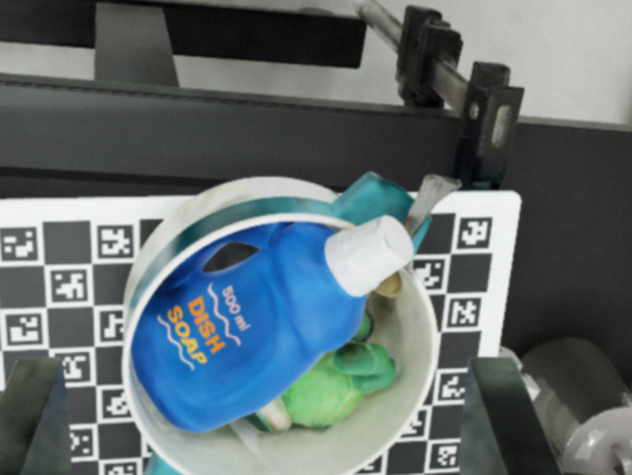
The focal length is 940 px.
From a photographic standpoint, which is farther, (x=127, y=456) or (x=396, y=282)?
(x=127, y=456)

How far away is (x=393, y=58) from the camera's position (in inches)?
49.88

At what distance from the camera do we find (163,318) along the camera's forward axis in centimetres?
36.7

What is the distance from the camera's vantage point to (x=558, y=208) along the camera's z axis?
19.68 inches

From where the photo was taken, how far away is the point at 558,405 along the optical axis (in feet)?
1.617

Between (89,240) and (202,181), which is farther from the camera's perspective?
(202,181)

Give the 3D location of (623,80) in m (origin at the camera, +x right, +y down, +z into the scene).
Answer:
(0.434, -0.221, 1.353)

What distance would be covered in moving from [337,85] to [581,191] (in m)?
0.796

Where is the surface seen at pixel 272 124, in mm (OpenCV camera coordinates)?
(-21, -54, 448)

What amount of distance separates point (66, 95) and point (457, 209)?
0.184 m

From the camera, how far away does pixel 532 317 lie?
52.6cm

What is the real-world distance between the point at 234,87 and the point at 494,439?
1136 mm

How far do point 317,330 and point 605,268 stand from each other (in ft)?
0.790

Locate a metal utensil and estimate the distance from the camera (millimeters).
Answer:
(418,214), 345 millimeters

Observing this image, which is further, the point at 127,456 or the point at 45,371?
the point at 127,456

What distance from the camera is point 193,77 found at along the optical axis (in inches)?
47.98

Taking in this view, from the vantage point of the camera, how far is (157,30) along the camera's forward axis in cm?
98.0

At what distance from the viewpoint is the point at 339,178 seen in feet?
1.533
